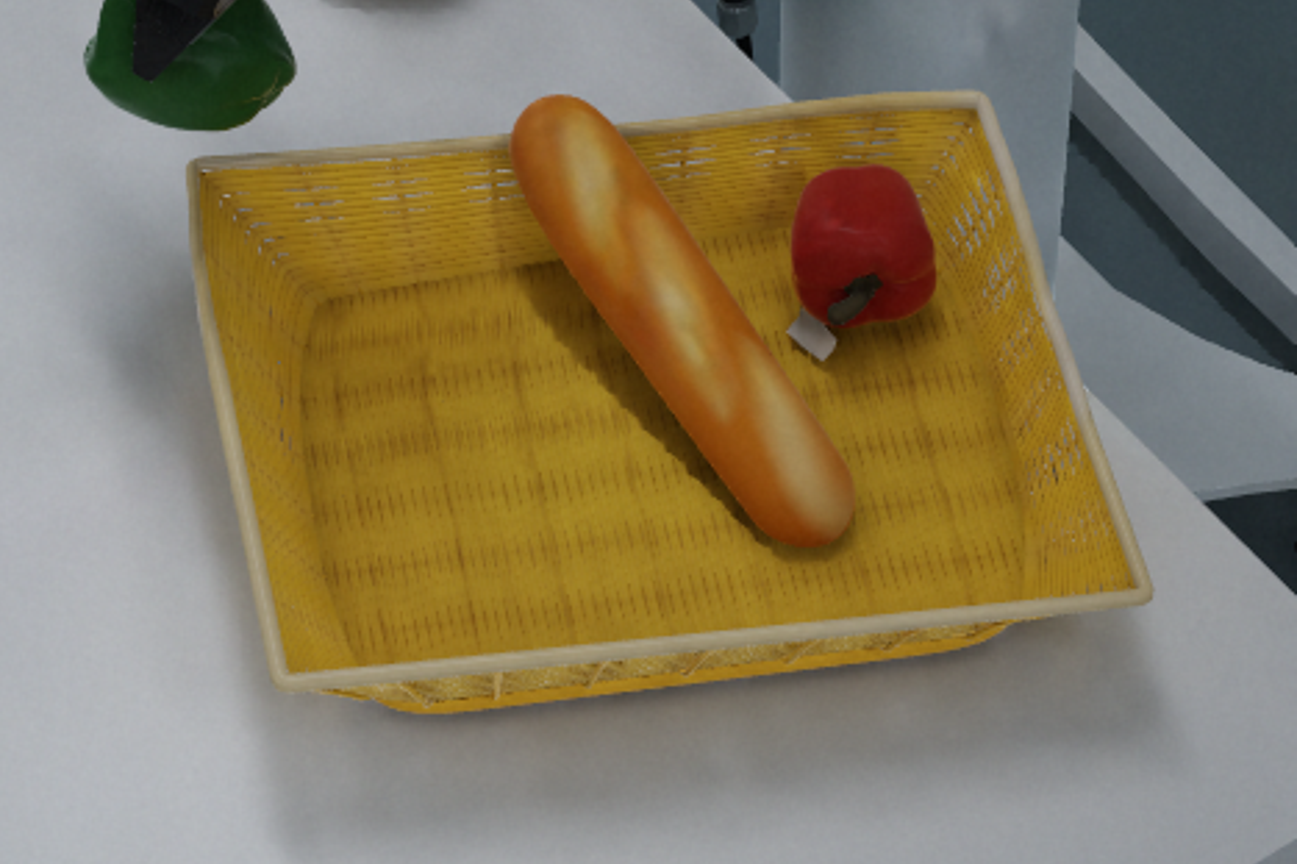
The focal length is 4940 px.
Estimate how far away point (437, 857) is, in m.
2.208
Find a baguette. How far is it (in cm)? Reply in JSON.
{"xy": [587, 173], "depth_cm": 235.1}
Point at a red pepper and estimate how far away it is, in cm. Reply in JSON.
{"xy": [873, 268], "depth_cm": 234.2}
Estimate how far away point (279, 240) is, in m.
2.400
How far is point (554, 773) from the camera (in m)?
2.235
